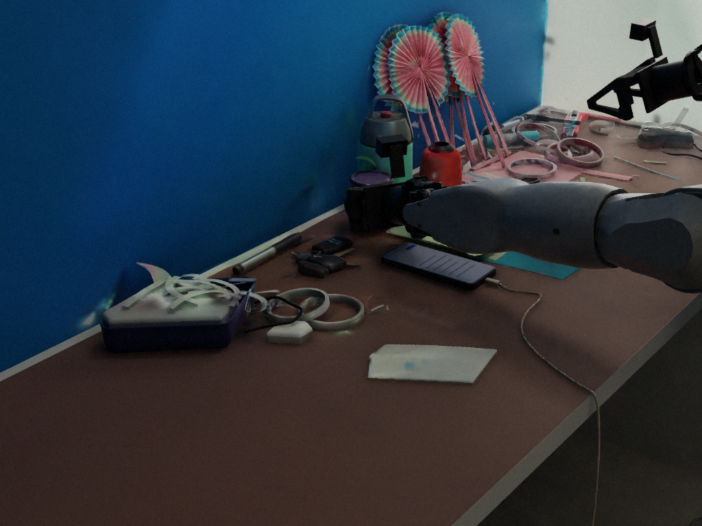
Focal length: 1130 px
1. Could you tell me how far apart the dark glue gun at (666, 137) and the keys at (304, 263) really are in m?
0.87
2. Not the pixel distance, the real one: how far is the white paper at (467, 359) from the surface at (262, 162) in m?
0.49
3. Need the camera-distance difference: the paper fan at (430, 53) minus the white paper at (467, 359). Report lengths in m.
0.52
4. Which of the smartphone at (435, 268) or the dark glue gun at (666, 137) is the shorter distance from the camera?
smartphone
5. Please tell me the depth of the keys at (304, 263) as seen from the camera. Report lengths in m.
1.65
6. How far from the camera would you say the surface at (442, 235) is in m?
1.52
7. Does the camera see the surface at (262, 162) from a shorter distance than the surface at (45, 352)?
no
